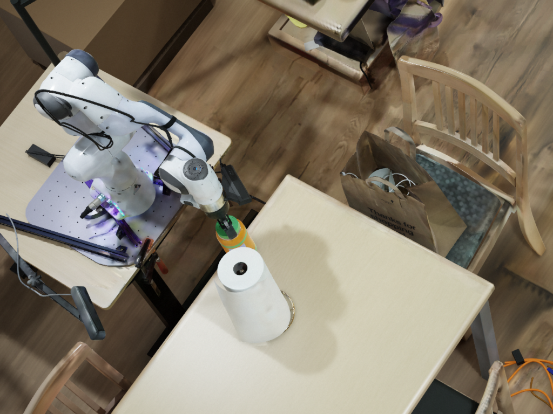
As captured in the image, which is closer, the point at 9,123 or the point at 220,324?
the point at 220,324

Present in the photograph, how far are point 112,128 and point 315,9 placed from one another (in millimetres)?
1422

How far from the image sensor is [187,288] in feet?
17.51

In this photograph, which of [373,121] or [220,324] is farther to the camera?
[373,121]

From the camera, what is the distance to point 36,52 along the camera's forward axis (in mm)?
5737

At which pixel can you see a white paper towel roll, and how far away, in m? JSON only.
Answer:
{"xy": [249, 270], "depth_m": 4.109}

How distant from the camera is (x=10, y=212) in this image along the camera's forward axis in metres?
4.79

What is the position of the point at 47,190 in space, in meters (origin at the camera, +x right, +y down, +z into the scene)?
(-0.750, -0.054, 4.782)

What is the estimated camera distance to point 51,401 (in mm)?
4331

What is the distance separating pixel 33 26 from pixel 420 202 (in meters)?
1.41

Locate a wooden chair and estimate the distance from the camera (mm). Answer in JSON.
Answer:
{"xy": [479, 211], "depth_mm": 4682}

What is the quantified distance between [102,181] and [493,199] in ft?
4.11

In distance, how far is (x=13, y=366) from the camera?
5.36 metres

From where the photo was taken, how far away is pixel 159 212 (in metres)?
4.64

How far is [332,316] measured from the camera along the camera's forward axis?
430.4 centimetres

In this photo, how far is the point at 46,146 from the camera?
4.88 meters

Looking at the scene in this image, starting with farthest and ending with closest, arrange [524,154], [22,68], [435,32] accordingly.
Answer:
[22,68] > [435,32] > [524,154]

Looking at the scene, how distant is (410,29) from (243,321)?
155.8 centimetres

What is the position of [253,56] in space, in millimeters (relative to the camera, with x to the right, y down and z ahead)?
(-90, -592, 5735)
